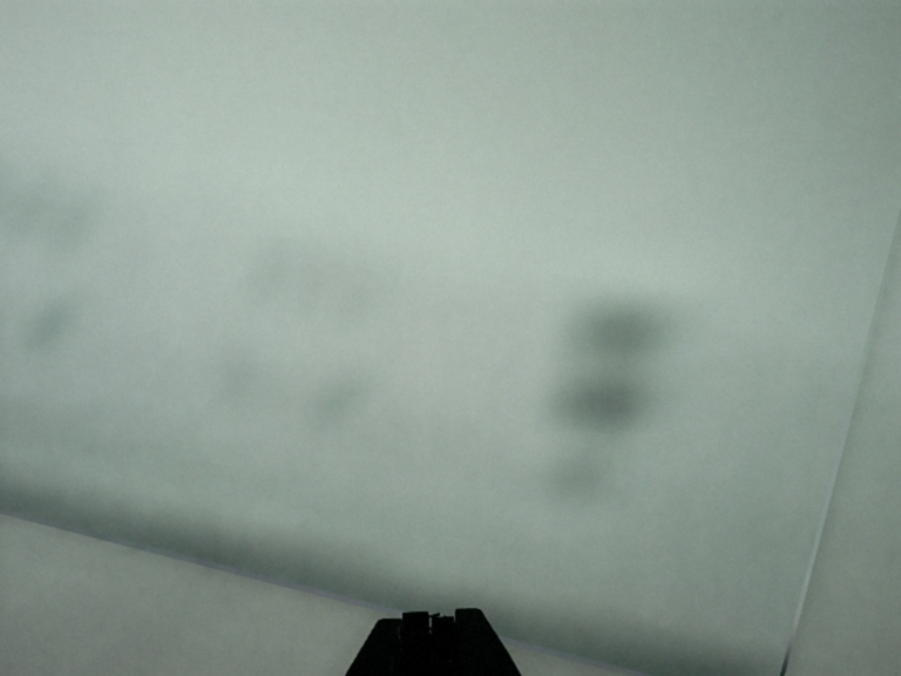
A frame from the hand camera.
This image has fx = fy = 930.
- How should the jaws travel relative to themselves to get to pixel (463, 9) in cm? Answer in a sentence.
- You'd move 0.5 cm to the right, 5.7 cm up and 6.8 cm forward.
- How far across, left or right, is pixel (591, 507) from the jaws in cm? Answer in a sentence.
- It comes to 2.3 cm to the right.
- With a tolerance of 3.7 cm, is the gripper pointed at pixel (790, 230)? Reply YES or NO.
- NO
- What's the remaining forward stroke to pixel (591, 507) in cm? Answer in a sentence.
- That'd be 3.8 cm.
